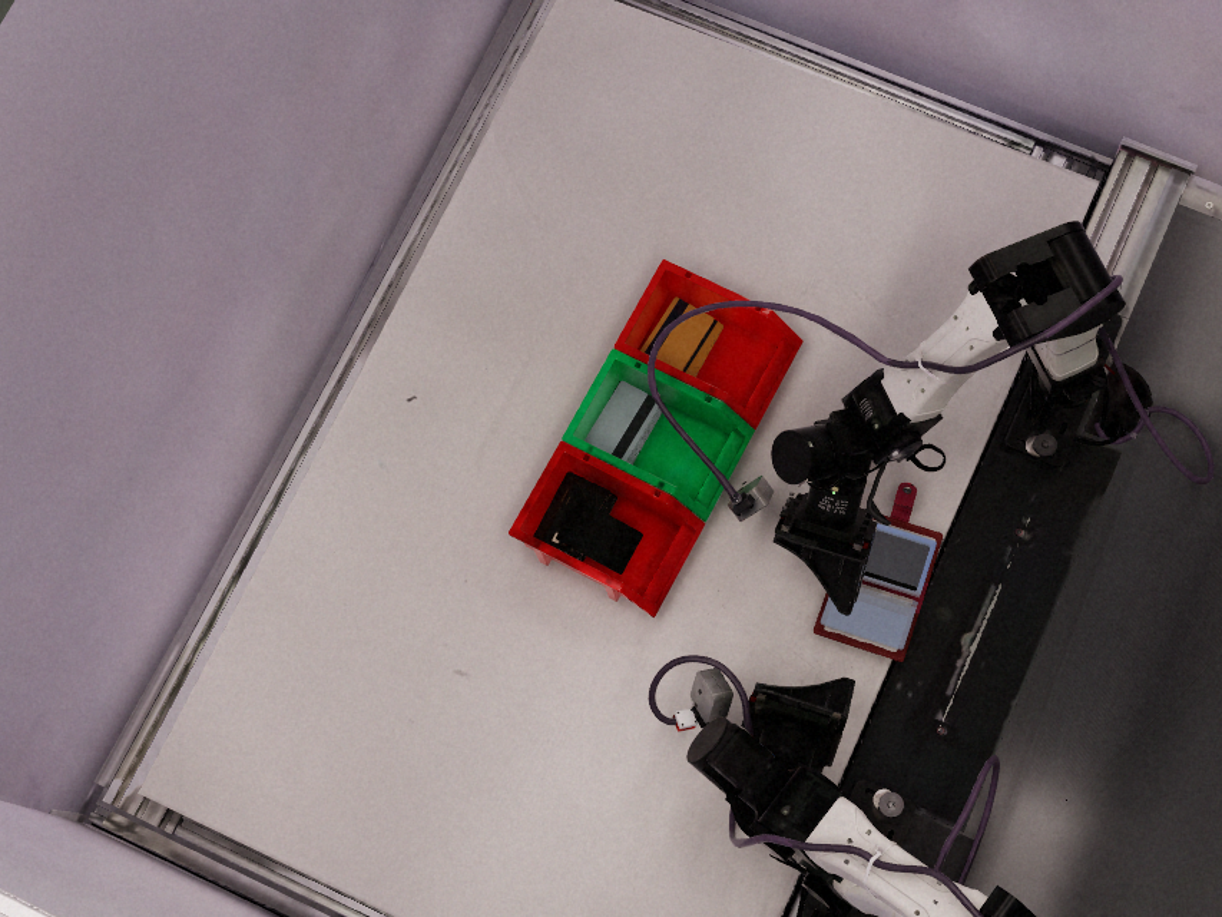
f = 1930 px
Does the red bin at (641, 502) measure wider than 30 centimetres across?
Options: Yes | No
Answer:
No
What is the maximum extent of the red bin at (641, 502)?
Options: 19 centimetres | 38 centimetres | 78 centimetres
Answer:
19 centimetres
Estimate how far the green bin at (661, 453) lies from the red bin at (641, 502) in the physical scene.
Options: 4 centimetres | 14 centimetres | 7 centimetres
Answer:
7 centimetres
